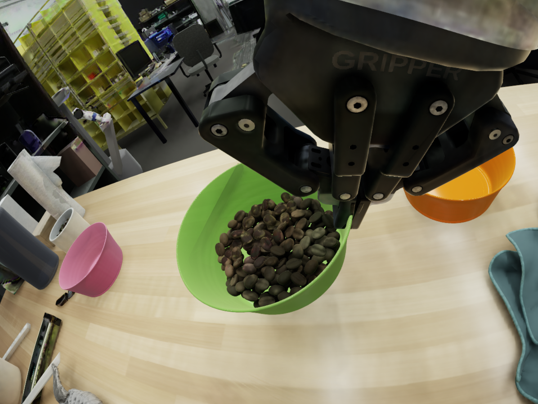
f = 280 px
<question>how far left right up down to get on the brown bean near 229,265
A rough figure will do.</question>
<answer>8 centimeters left, 2 centimeters down.</answer>
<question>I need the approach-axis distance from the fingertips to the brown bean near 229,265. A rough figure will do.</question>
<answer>4 centimeters.</answer>
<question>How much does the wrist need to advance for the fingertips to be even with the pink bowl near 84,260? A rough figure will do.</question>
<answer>20 centimeters.</answer>
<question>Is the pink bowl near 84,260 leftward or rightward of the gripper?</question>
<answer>Left.</answer>
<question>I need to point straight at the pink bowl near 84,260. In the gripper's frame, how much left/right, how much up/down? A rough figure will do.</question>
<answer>37 centimeters left, 2 centimeters up.</answer>
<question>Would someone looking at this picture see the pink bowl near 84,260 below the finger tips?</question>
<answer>Yes.</answer>
